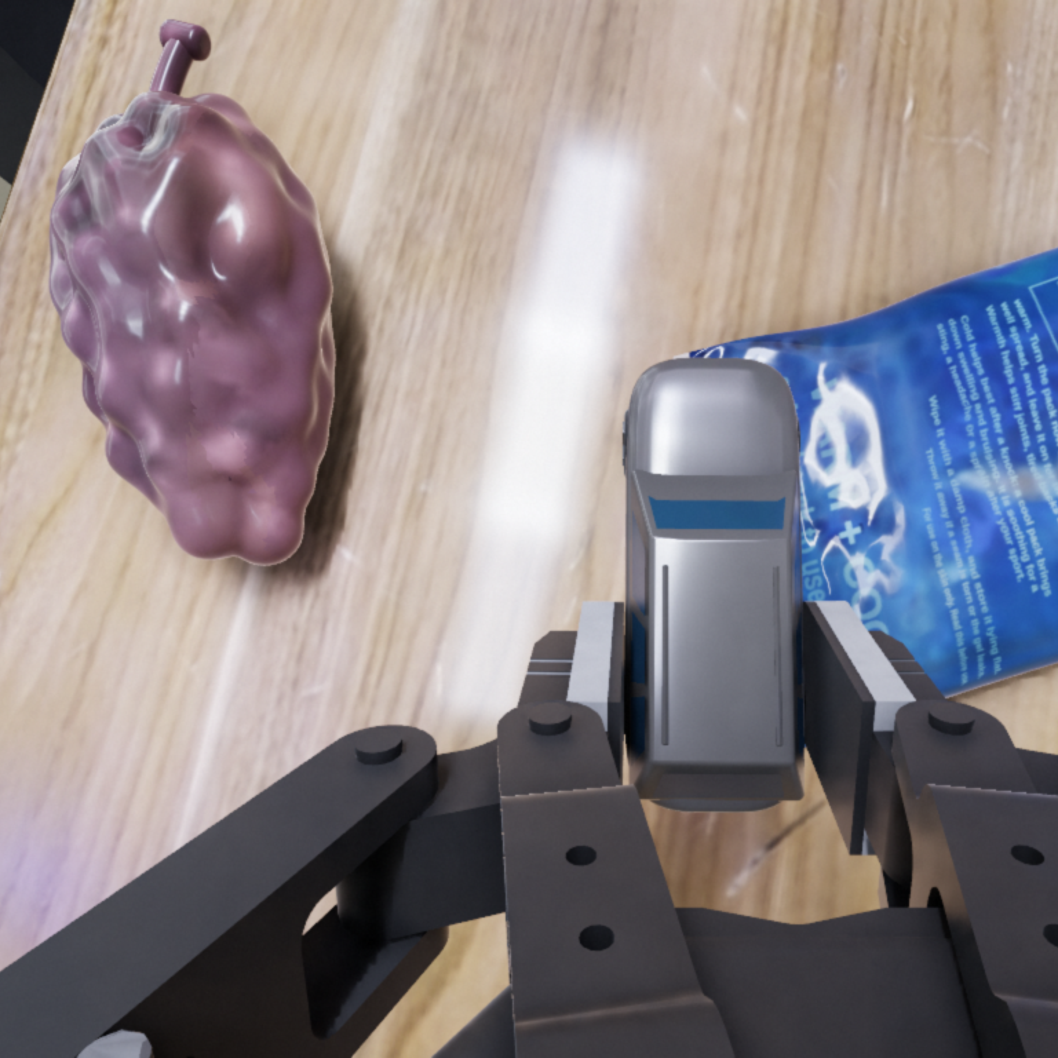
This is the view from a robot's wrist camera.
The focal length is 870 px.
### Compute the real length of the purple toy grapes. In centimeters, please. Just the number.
12

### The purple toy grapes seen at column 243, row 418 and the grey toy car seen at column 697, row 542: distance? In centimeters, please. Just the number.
14

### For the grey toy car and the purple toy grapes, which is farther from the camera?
purple toy grapes

